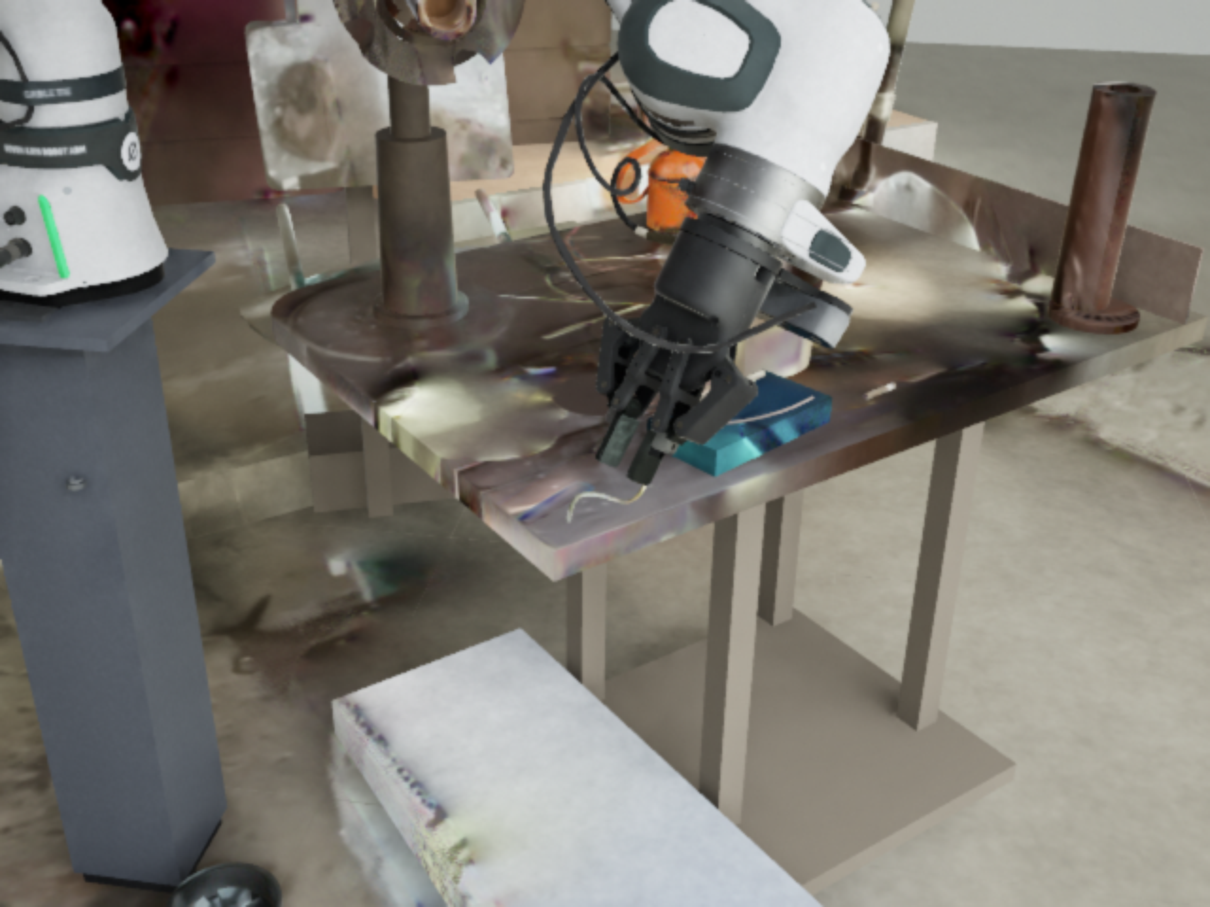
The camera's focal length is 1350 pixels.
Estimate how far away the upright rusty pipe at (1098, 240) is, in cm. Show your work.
Physical span ~ 22.6 cm
Endpoints: (1092, 332), (1111, 81)
Span in pixels = sqrt((1111 - 1092)**2 + (332 - 81)**2) = 252 px
Depth = focal length * physical span / span in pixels = 1350 * 22.6 / 252 = 121.1 cm
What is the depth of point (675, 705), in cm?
171.9
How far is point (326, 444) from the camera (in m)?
2.295
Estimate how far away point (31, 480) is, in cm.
132.0
